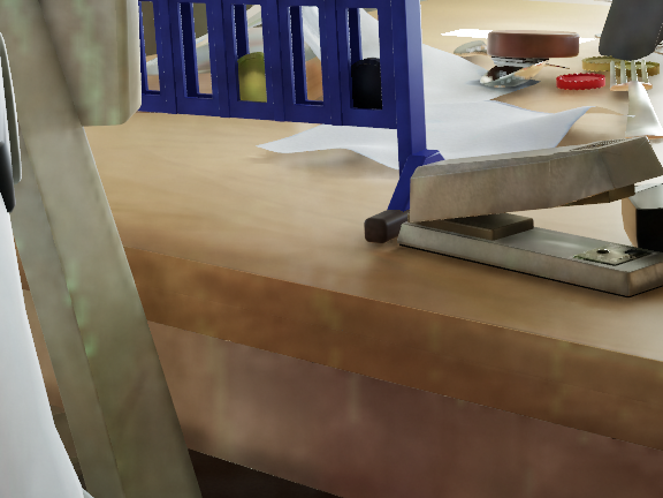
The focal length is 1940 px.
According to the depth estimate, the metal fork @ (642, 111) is 114.8 centimetres from the camera.
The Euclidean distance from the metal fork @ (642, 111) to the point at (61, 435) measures 72.7 centimetres.
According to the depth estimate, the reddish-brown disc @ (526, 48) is 127.8 centimetres from the camera.
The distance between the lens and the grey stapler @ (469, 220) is 88.1 centimetres.
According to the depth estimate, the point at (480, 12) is 165.3 centimetres from the camera.
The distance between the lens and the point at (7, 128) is 49.2 centimetres.
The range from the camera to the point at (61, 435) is 168.9 centimetres.
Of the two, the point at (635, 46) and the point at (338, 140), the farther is the point at (635, 46).
